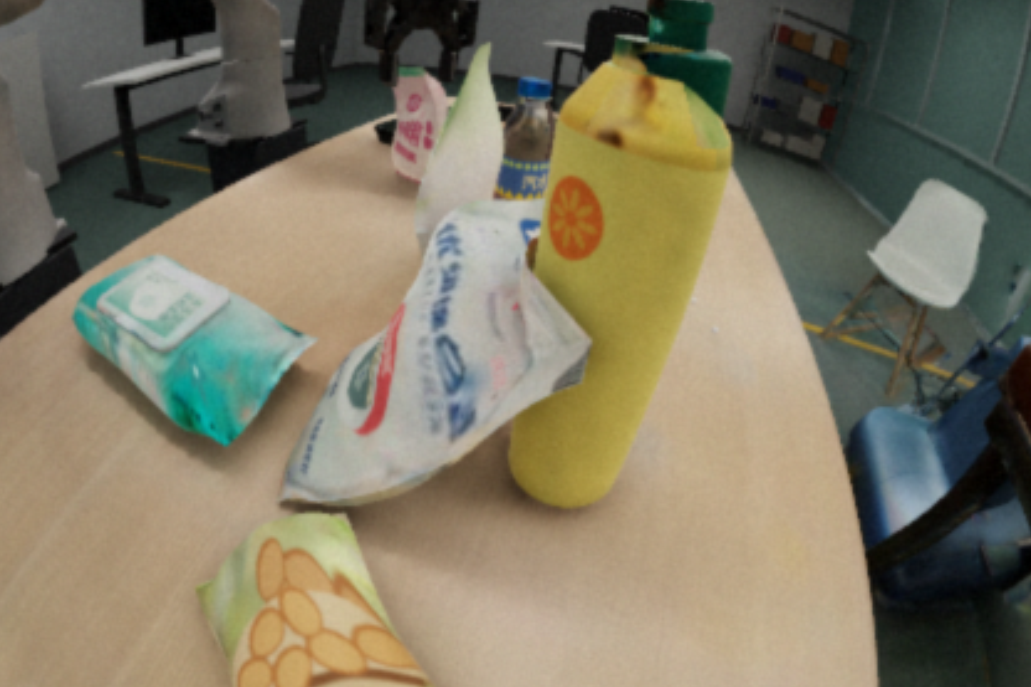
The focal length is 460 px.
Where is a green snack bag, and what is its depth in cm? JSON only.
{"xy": [293, 593], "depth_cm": 13.1}
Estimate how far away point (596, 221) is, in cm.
13.8
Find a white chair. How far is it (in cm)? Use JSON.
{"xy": [920, 298], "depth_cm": 121.4}
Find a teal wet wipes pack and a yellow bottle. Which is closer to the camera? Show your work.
Teal wet wipes pack: at (184, 338), depth ≈ 21.1 cm
Yellow bottle: at (635, 142), depth ≈ 12.1 cm
Compare the depths: 12.1 < 21.1
Closer: yellow bottle
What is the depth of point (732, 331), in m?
0.378
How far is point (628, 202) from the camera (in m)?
0.130
